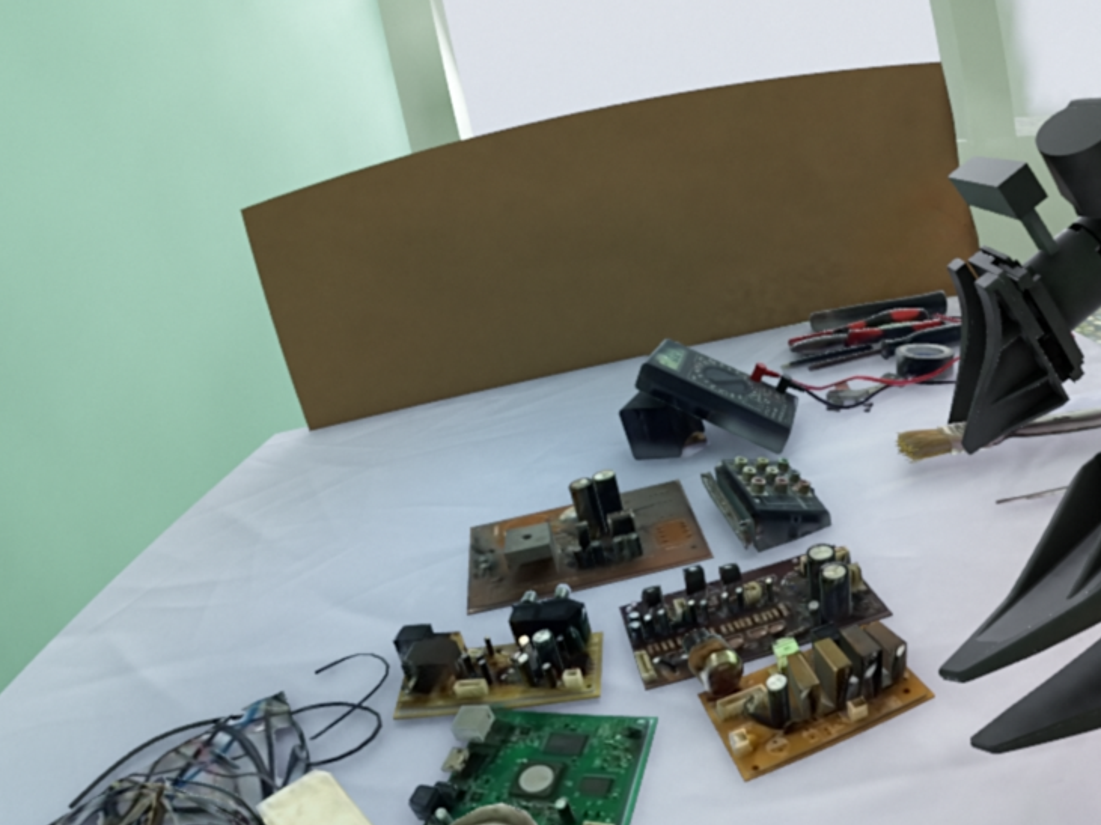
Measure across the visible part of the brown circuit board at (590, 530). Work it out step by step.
Physical span ≈ 16.0 cm
Edges: (468, 560), (691, 507)
Apparent span = √((691 - 468)² + (560 - 507)²) = 229 px
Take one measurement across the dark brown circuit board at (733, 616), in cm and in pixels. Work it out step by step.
Physical span ≈ 12.0 cm
Edges: (635, 663), (850, 562)
Apparent span = √((850 - 635)² + (663 - 562)²) = 238 px
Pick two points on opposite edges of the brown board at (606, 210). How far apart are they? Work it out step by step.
Physical span ≈ 29.8 cm
Edges: (585, 110), (637, 356)
Apparent span = √((637 - 585)² + (356 - 110)²) = 251 px
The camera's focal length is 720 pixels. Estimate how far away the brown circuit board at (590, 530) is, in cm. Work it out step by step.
Distance = focal length · physical span / apparent span = 720 · 16.0 / 229 = 50.3 cm
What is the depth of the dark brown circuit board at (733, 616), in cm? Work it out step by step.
Distance = focal length · physical span / apparent span = 720 · 12.0 / 238 = 36.3 cm
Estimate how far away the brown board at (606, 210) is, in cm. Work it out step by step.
Distance = focal length · physical span / apparent span = 720 · 29.8 / 251 = 85.5 cm
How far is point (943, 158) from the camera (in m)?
0.809
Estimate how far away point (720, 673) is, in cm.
31.3
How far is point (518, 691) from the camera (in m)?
0.350
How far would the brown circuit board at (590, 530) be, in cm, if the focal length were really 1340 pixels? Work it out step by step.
Distance = focal length · physical span / apparent span = 1340 · 16.0 / 229 = 93.6 cm
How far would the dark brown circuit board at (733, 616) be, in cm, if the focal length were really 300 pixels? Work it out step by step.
Distance = focal length · physical span / apparent span = 300 · 12.0 / 238 = 15.1 cm
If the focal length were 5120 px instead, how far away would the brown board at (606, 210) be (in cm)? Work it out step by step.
Distance = focal length · physical span / apparent span = 5120 · 29.8 / 251 = 607.9 cm
